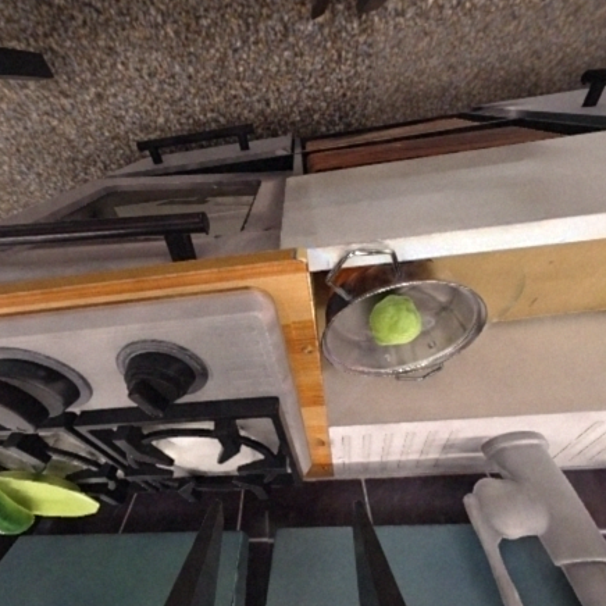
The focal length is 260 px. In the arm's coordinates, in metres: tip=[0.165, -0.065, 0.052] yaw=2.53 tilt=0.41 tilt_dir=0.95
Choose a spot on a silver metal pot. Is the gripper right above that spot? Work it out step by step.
Silver metal pot: pixel (350, 344)
Where the gripper would land: (291, 347)
Gap right in the picture ~ 0.047 m
Gap up in the picture ~ -0.039 m
Picture right, in the arm's axes = (cos(yaw), sin(yaw)) = (cos(2.53), sin(2.53)) = (-0.819, 0.574)
Picture up, in the arm's axes = (-sin(yaw), cos(yaw)) = (-0.574, -0.819)
Move = gap right * picture right + gap up * picture up = 0.047 * (-0.819, 0.574) + (-0.039) * (-0.574, -0.819) = (-0.016, 0.059) m
New position = tip + move = (0.165, -0.065) + (-0.016, 0.059) = (0.149, -0.006) m
Distance to move = sqrt((-0.016)**2 + 0.059**2) = 0.061 m
Lined up (within 0.02 m)? 0.061 >= 0.02, so no
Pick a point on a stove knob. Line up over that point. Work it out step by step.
Stove knob: pixel (148, 377)
Where the gripper would land: (291, 347)
Gap right in the picture ~ -0.069 m
Gap up in the picture ~ 0.008 m (as if seen from straight overhead; perspective puts the point's pixel below the landing spot)
Picture right, in the arm's axes = (cos(yaw), sin(yaw)) = (cos(2.53), sin(2.53)) = (-0.819, 0.574)
Picture up, in the arm's axes = (-sin(yaw), cos(yaw)) = (-0.574, -0.819)
Move = gap right * picture right + gap up * picture up = -0.069 * (-0.819, 0.574) + 0.008 * (-0.574, -0.819) = (0.052, -0.046) m
New position = tip + move = (0.165, -0.065) + (0.052, -0.046) = (0.217, -0.111) m
Distance to move = sqrt(0.052**2 + (-0.046)**2) = 0.069 m
Lined up before moving (within 0.02 m)? 0.069 >= 0.02, so no
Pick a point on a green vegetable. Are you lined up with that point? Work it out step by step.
Green vegetable: pixel (387, 327)
Where the gripper would land: (291, 347)
Gap right in the picture ~ 0.058 m
Gap up in the picture ~ 0.008 m
Picture right, in the arm's axes = (cos(yaw), sin(yaw)) = (cos(2.53), sin(2.53)) = (-0.819, 0.574)
Picture up, in the arm's axes = (-sin(yaw), cos(yaw)) = (-0.574, -0.819)
Move = gap right * picture right + gap up * picture up = 0.058 * (-0.819, 0.574) + 0.008 * (-0.574, -0.819) = (-0.052, 0.027) m
New position = tip + move = (0.165, -0.065) + (-0.052, 0.027) = (0.113, -0.038) m
Distance to move = sqrt((-0.052)**2 + 0.027**2) = 0.059 m
Lined up (within 0.02 m)? 0.059 >= 0.02, so no
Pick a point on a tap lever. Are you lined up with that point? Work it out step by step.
Tap lever: pixel (491, 509)
Where the gripper would land: (291, 347)
Gap right in the picture ~ 0.147 m
Gap up in the picture ~ -0.123 m
Picture right, in the arm's axes = (cos(yaw), sin(yaw)) = (cos(2.53), sin(2.53)) = (-0.819, 0.574)
Picture up, in the arm's axes = (-sin(yaw), cos(yaw)) = (-0.574, -0.819)
Move = gap right * picture right + gap up * picture up = 0.147 * (-0.819, 0.574) + (-0.123) * (-0.574, -0.819) = (-0.050, 0.185) m
New position = tip + move = (0.165, -0.065) + (-0.050, 0.185) = (0.115, 0.120) m
Distance to move = sqrt((-0.050)**2 + 0.185**2) = 0.192 m
Lined up (within 0.02 m)? 0.192 >= 0.02, so no
